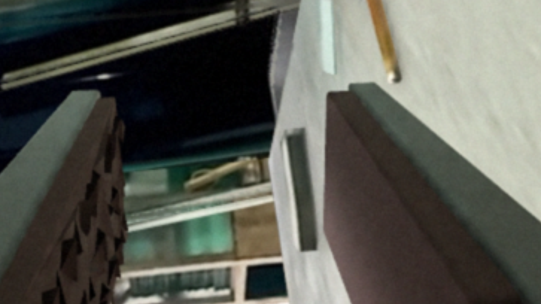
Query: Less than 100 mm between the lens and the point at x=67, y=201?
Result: yep
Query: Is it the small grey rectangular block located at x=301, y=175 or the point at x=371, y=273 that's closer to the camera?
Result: the point at x=371, y=273
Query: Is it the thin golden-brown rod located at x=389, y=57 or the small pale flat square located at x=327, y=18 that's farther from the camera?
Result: the small pale flat square
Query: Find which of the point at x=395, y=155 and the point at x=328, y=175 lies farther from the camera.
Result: the point at x=328, y=175
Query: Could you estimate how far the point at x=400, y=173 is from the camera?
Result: 65 mm
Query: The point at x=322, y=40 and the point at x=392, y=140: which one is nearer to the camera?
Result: the point at x=392, y=140
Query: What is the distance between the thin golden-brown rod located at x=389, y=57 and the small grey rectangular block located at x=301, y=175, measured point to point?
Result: 447 mm
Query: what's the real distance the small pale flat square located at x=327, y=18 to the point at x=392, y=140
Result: 805 mm
